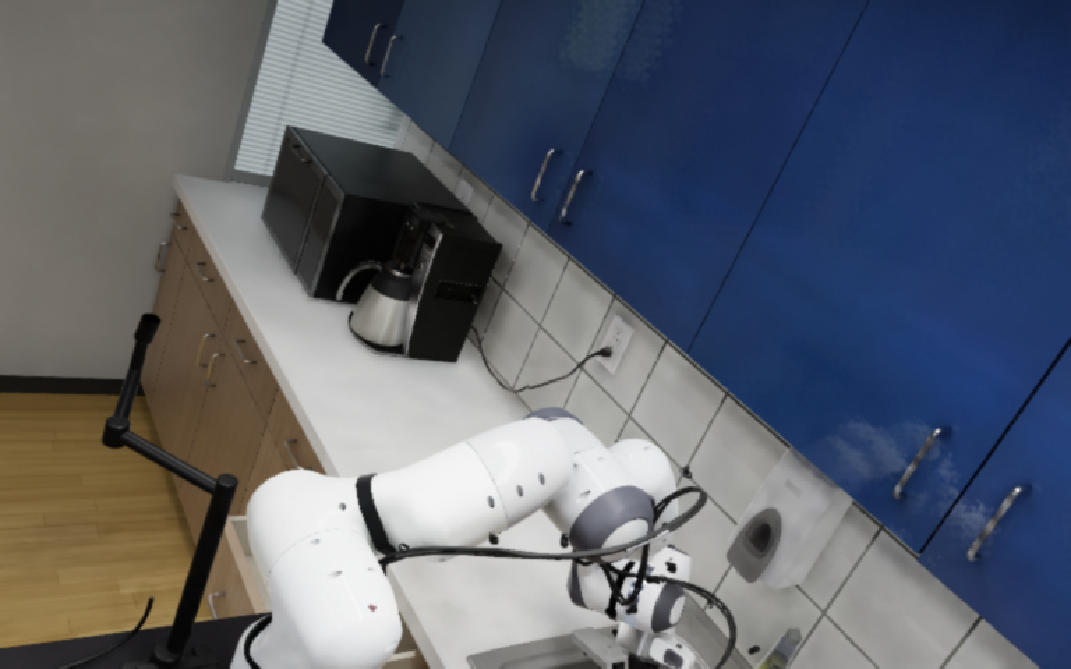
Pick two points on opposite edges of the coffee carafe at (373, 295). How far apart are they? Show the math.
Real span: about 20.2 cm
Edges: (367, 339), (378, 262)
Span in the image = sqrt((378 - 367)^2 + (339 - 262)^2) = 78 px
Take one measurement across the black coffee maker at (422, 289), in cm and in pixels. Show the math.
Real span: about 41.8 cm
Edges: (396, 356), (454, 209)
Span in the image = sqrt((454 - 396)^2 + (356 - 209)^2) = 158 px
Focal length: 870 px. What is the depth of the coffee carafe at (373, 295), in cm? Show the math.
Distance from the camera = focal length * real span / span in the image = 870 * 20.2 / 78 = 225.3 cm
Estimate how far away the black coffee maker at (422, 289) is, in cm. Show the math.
Distance from the camera = focal length * real span / span in the image = 870 * 41.8 / 158 = 230.2 cm
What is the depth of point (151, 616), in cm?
231.0
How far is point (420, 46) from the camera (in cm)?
210.6
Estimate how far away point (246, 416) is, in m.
2.229
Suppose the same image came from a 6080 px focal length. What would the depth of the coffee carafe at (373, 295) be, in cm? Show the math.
Distance from the camera = focal length * real span / span in the image = 6080 * 20.2 / 78 = 1574.6 cm
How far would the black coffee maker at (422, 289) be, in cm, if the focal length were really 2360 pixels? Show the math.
Distance from the camera = focal length * real span / span in the image = 2360 * 41.8 / 158 = 624.4 cm
